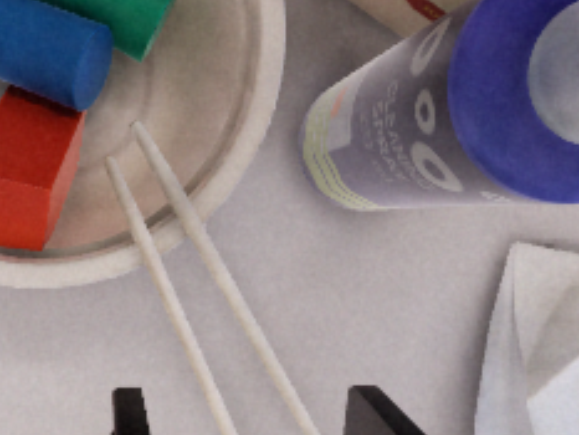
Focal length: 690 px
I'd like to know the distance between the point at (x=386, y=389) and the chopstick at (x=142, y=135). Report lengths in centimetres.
roughly 15.7 centimetres
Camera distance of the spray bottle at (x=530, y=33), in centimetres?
roughly 15.4 centimetres
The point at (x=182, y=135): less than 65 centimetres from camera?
yes
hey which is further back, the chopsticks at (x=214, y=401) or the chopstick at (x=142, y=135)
the chopsticks
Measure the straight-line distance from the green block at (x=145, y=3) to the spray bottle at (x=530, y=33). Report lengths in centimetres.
roughly 13.0 centimetres
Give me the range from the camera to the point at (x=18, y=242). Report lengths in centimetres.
roughly 21.2 centimetres
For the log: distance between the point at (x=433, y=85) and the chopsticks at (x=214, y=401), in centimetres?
roughly 12.7 centimetres
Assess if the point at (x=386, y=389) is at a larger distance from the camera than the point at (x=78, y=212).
yes
